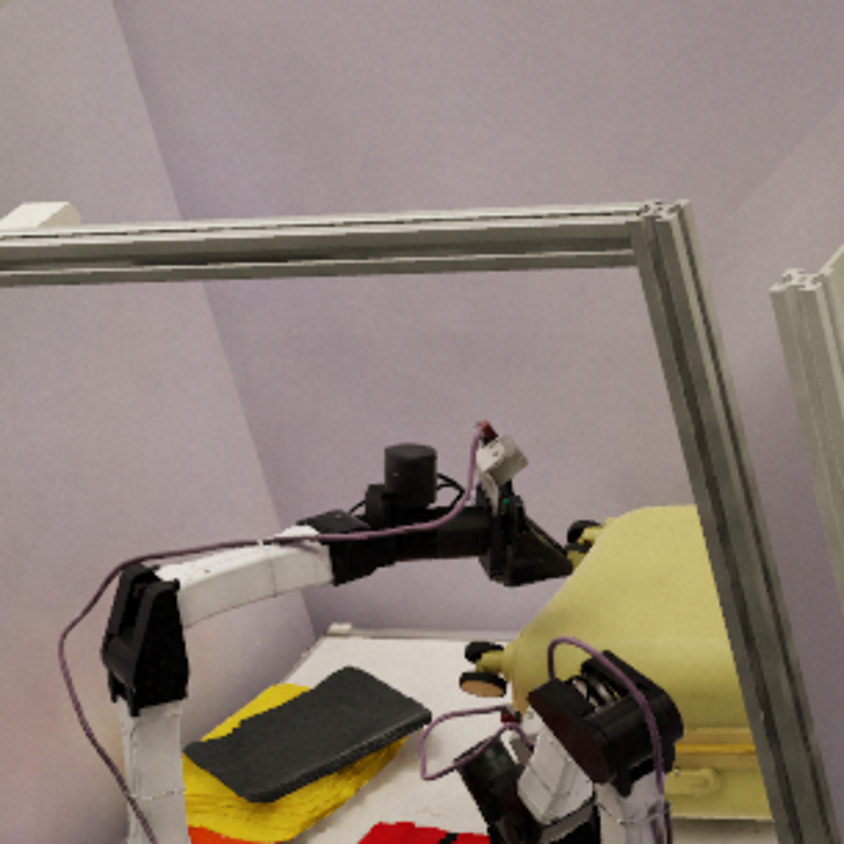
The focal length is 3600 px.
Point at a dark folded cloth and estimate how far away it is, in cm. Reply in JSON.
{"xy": [358, 698], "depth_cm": 431.8}
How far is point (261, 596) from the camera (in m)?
3.769
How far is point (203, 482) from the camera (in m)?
4.424
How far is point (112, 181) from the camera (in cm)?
425.1
